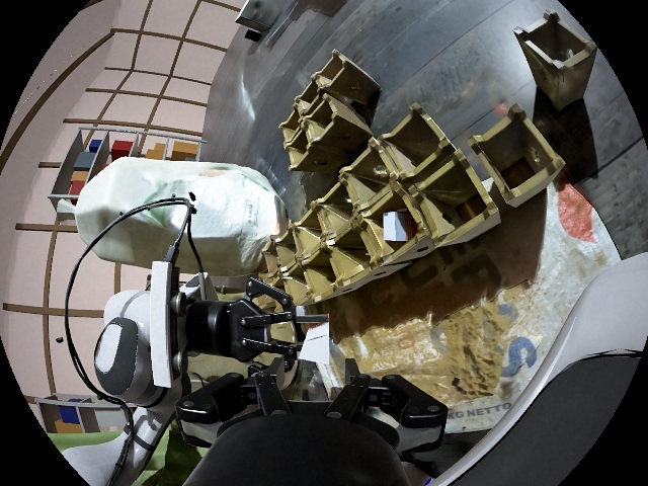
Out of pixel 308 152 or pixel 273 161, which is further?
pixel 273 161

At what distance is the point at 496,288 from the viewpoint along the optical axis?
29.9cm

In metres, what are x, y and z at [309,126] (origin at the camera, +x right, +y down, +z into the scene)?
(-0.035, -0.278, 0.504)

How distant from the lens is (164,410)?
23.0 centimetres

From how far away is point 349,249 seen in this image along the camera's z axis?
0.452 metres

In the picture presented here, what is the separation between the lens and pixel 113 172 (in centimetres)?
42.5

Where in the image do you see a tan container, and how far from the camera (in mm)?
(453,204), 346 mm

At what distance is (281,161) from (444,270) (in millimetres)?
724

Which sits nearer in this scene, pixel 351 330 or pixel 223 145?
pixel 351 330

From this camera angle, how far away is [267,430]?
0.163 feet

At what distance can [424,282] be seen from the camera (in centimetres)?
41.1

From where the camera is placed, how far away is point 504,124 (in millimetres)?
194

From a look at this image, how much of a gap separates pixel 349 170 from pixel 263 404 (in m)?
0.379

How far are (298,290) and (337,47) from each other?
83.6 cm

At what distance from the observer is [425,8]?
1.162 ft

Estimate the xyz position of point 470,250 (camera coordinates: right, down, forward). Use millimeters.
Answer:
(249, 13, 341)

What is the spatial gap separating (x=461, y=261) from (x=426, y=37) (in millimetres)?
541

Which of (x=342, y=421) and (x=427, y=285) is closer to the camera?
(x=342, y=421)
